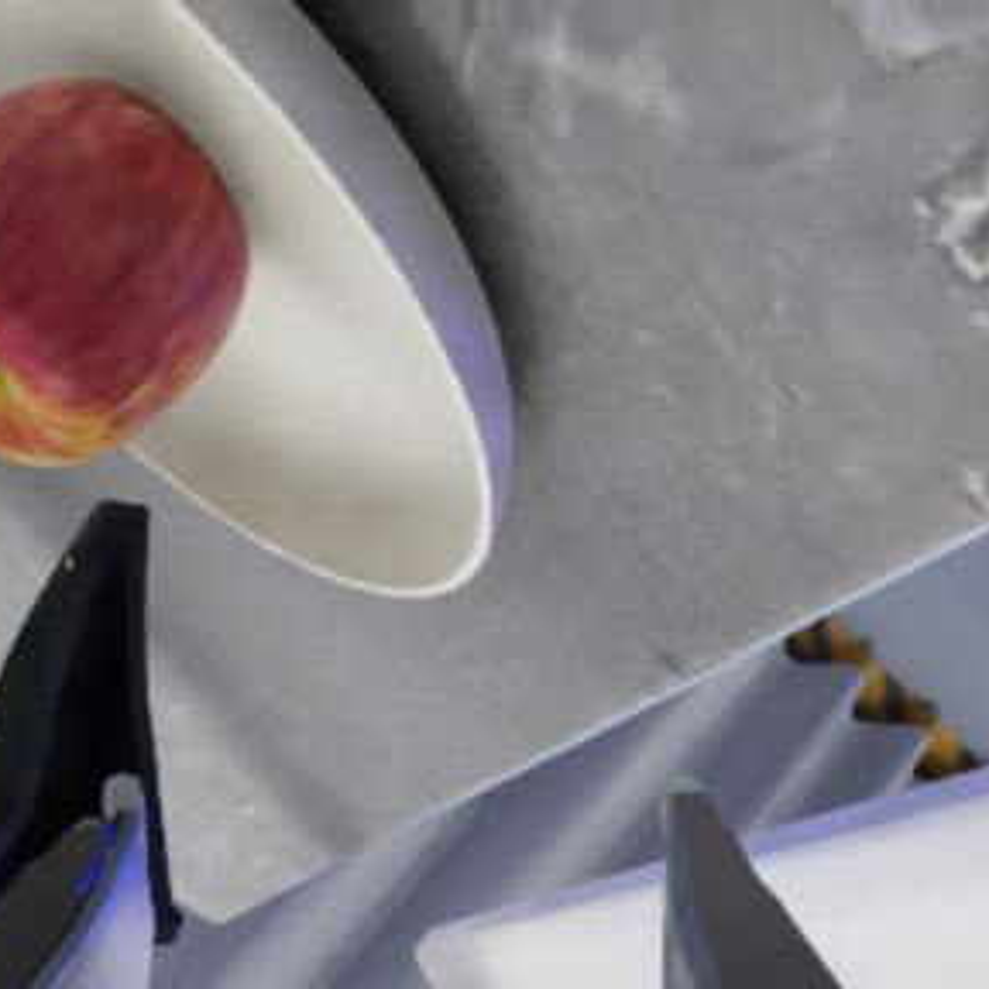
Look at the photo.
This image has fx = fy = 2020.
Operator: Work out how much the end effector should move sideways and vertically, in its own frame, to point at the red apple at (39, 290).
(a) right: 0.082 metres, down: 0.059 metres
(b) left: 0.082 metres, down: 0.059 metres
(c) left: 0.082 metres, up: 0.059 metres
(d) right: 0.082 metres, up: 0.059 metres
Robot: (b)
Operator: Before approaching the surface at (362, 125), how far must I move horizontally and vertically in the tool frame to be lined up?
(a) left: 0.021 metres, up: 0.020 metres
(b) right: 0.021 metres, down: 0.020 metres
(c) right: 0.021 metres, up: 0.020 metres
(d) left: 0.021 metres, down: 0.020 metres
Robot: (d)
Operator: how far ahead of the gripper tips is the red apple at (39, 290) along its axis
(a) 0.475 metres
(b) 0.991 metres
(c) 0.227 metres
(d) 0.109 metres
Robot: (c)
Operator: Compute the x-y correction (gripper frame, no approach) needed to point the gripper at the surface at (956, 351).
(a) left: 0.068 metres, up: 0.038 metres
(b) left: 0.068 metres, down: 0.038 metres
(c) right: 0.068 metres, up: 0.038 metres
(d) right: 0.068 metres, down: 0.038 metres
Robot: (d)
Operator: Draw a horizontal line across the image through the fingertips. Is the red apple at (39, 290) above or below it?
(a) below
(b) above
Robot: (b)
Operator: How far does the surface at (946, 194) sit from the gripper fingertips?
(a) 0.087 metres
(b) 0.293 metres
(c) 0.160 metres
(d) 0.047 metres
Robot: (c)
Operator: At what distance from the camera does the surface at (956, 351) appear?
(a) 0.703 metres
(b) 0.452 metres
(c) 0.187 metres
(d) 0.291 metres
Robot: (d)
